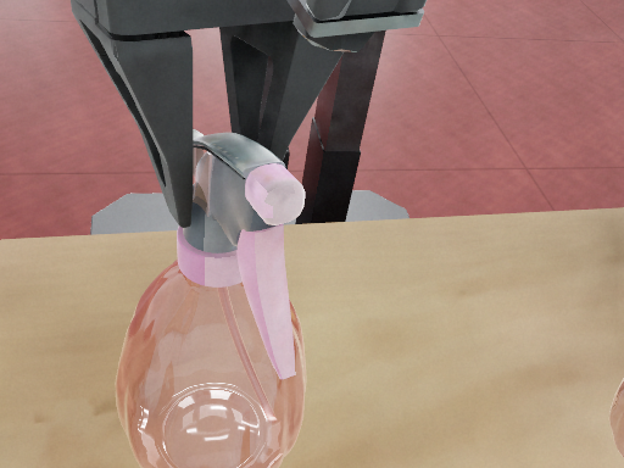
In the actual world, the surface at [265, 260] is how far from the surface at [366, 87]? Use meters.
0.638 m
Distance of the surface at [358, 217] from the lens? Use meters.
1.325 m
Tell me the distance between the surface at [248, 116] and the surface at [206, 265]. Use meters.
0.056 m
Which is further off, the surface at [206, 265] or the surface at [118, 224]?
The surface at [118, 224]
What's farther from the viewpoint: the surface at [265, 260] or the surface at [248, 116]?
The surface at [248, 116]
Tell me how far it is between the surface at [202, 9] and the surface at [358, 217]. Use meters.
1.151 m
